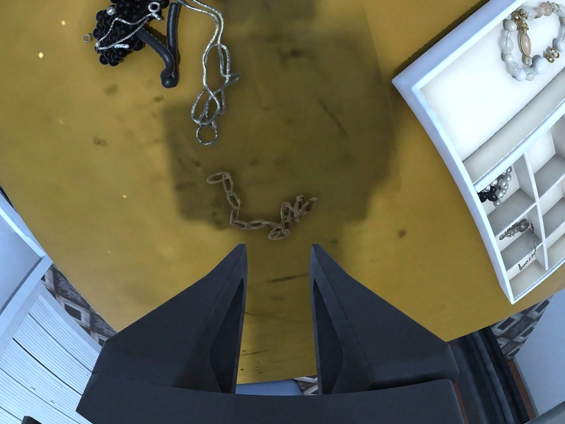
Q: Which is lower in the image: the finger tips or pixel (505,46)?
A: the finger tips
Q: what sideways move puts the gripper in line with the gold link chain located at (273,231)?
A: 3 millimetres to the left
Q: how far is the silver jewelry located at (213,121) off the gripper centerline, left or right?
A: 33 millimetres to the left
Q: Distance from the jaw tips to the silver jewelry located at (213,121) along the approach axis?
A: 44 millimetres
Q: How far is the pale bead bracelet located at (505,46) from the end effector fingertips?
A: 158 millimetres
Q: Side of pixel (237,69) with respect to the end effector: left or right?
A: left
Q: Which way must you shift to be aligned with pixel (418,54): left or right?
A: right
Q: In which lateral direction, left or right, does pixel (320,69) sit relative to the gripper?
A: right
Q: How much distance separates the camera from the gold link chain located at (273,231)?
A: 168 millimetres
